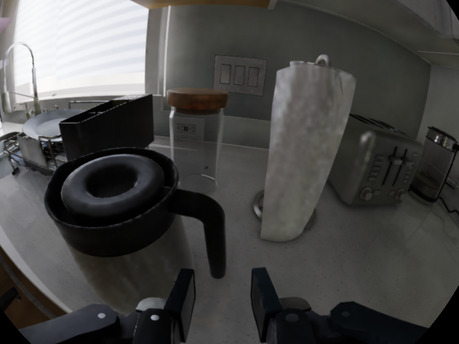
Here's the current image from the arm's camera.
The white paper towel roll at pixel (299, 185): still ahead of the fingertips after they advance 7 cm in the direction they face?
Yes
How much more forward travel do the fingers need to be level with the spot at pixel (297, 158), in cm?
16.6 cm along the approach axis.
Give the sideways, vertical and forward/back distances from the fingertips to the spot at pixel (145, 143). I need it in cm.
Travel 20.4 cm to the left, 12.8 cm up and 36.6 cm forward.
Do you know how far the fingertips are from the spot at pixel (274, 173), in cm?
The fingertips are 21.5 cm from the spot at pixel (274, 173).
Based on the wrist camera, what up or down move of the end effector aligns it with the white paper towel roll, in cm?
The white paper towel roll is 3.8 cm up.
How far to the left or right of where the gripper is pointing is the white paper towel roll, in cm?
11.7 cm to the right or so.
Side of the spot at pixel (297, 158) with respect to the end effector: left or right?
Pretty sure it's right.
